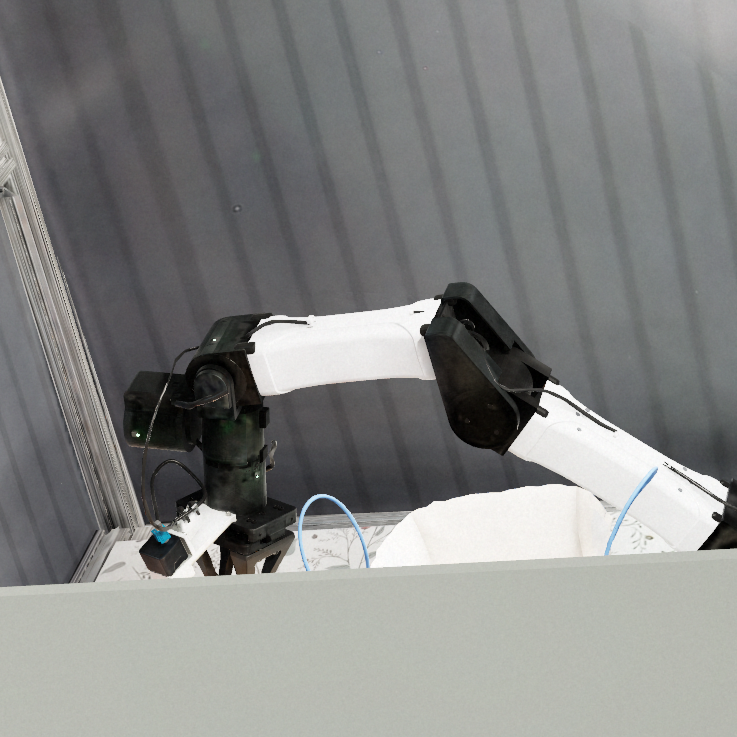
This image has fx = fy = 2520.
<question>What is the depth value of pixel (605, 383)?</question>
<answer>2.60 meters</answer>
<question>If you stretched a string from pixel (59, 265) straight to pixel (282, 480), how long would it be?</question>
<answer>0.34 meters</answer>
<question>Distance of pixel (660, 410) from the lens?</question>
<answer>2.60 meters</answer>
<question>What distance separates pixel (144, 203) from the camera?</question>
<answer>2.61 meters</answer>
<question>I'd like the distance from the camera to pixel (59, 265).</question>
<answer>2.68 meters</answer>
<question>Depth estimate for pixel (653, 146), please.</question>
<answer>2.44 meters</answer>
